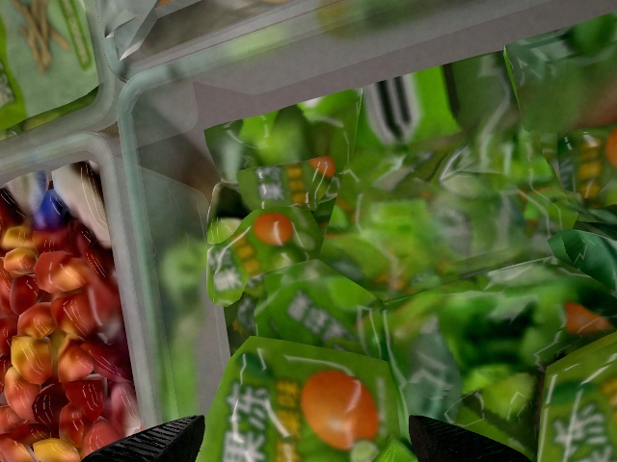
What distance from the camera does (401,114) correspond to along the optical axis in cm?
20.5

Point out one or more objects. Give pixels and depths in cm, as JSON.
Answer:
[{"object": "green jelly packet", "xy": [311, 151], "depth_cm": 22.6}]

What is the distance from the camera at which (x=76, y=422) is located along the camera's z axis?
0.213 m

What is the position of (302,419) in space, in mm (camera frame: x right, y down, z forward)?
(-3, 93, 183)

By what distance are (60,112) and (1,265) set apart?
113 mm

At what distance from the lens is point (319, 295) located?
0.206m

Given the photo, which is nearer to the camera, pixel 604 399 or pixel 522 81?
pixel 604 399

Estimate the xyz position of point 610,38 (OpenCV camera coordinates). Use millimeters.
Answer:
(131, -83, 161)

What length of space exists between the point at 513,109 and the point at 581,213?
6.5cm

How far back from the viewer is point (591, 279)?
6.71 inches

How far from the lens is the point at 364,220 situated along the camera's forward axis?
0.720ft

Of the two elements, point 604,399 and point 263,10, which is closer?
point 604,399

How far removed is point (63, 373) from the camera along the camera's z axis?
0.220m

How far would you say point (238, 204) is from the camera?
0.776 feet

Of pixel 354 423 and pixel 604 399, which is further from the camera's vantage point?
pixel 354 423

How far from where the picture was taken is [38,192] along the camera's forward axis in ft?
0.762

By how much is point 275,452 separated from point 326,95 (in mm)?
188

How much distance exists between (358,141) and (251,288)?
106 millimetres
